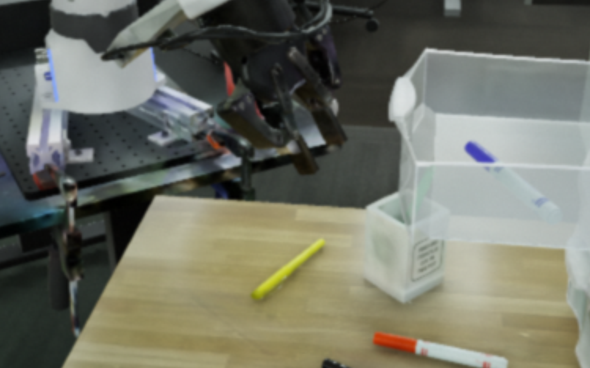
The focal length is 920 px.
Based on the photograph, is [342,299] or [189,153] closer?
[342,299]

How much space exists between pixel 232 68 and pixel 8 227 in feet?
1.689

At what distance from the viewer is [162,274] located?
1.079 meters

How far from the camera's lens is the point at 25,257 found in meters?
2.351

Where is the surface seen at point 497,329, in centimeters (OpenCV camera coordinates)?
(21.7, 15.6, 98.4)

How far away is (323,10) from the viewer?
2.582 feet

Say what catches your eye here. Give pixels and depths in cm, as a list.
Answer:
- white marker (482, 362): 92.2 cm

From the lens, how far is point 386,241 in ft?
3.320

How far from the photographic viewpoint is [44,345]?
2.150m

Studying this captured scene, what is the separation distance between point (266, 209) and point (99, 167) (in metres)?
0.246

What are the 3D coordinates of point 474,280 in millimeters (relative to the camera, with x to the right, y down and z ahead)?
(207, 112, 1063)

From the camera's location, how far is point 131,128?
1.378 meters

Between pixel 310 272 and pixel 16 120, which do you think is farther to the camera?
pixel 16 120

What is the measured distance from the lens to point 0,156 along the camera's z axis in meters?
1.331

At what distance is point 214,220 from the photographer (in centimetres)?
118.1

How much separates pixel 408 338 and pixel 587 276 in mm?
201

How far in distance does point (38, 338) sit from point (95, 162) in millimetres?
1023

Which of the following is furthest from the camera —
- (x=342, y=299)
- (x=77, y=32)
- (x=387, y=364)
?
(x=77, y=32)
